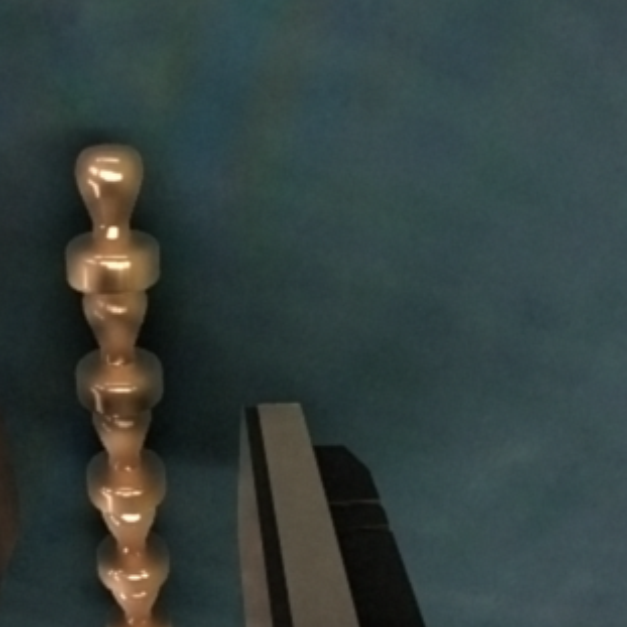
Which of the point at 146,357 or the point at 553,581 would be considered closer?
the point at 146,357

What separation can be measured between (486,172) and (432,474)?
0.155 ft

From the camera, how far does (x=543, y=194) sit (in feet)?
0.282

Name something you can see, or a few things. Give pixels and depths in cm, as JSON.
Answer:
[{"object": "beaded rod", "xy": [115, 289], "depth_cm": 7.1}]

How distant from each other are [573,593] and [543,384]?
0.054 meters

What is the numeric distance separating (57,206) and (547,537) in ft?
0.325

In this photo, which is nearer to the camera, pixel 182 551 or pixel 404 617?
pixel 404 617

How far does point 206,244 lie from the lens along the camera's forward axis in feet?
0.270

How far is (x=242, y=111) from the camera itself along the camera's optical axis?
0.076 metres

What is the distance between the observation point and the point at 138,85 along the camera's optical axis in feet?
0.240

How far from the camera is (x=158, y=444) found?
0.093 m

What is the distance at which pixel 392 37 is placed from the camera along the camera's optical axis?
7.5 cm

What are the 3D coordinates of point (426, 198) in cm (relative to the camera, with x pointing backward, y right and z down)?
(-8.4, 1.5, -1.5)

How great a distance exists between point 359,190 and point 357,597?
0.049 meters

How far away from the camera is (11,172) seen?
0.075 m

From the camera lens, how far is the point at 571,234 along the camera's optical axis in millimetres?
89

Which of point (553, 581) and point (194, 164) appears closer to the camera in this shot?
point (194, 164)

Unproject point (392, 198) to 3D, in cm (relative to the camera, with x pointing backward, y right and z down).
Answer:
(-8.3, 1.0, -1.5)
